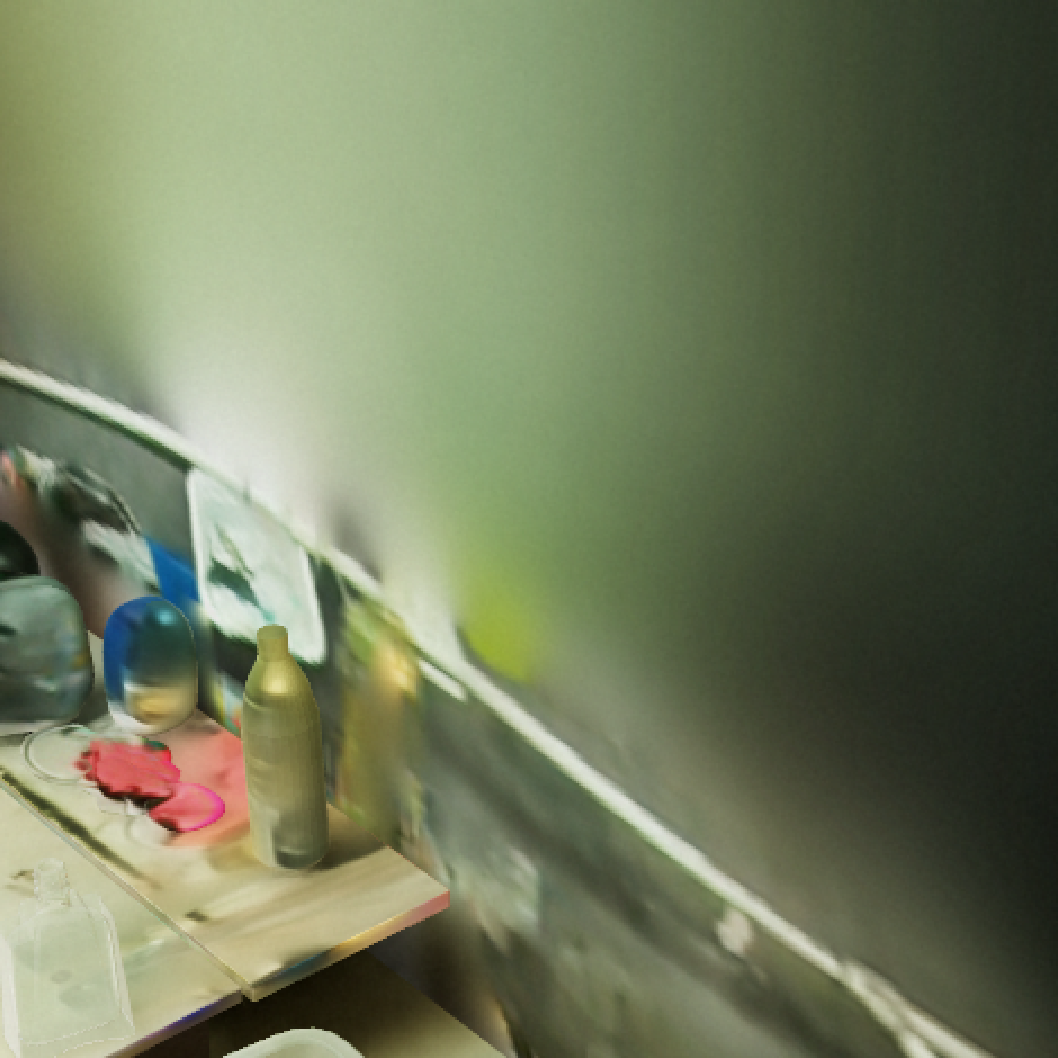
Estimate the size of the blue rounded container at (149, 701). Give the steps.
Actual size ≈ 13.8 cm
Edge pixels: (145, 596), (154, 736)
Size in pixels = √((154 - 145)² + (736 - 596)²) = 140 px
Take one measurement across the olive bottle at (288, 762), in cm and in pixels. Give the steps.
Actual size ≈ 7.1 cm
Edge pixels: (245, 766), (323, 759)
Size in pixels = √((323 - 245)² + (766 - 759)²) = 78 px
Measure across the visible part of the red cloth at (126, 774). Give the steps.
Actual size ≈ 9.3 cm
Edge pixels: (83, 774), (180, 774)
Size in pixels = 180 - 83 = 97 px
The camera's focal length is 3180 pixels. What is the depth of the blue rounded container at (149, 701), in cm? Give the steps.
Depth = focal length · actual size / size in pixels = 3180 · 13.8 / 140 = 313.5 cm
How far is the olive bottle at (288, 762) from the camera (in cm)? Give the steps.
Depth = focal length · actual size / size in pixels = 3180 · 7.1 / 78 = 289.5 cm
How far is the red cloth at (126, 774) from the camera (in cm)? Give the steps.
Depth = focal length · actual size / size in pixels = 3180 · 9.3 / 97 = 304.9 cm
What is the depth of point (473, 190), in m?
2.555
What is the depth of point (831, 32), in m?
2.159
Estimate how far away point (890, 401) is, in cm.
222.0
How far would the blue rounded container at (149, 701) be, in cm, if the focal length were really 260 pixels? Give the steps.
Depth = focal length · actual size / size in pixels = 260 · 13.8 / 140 = 25.6 cm
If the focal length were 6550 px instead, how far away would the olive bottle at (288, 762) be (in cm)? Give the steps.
Depth = focal length · actual size / size in pixels = 6550 · 7.1 / 78 = 596.2 cm
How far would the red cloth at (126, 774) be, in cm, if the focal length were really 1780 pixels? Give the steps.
Depth = focal length · actual size / size in pixels = 1780 · 9.3 / 97 = 170.7 cm
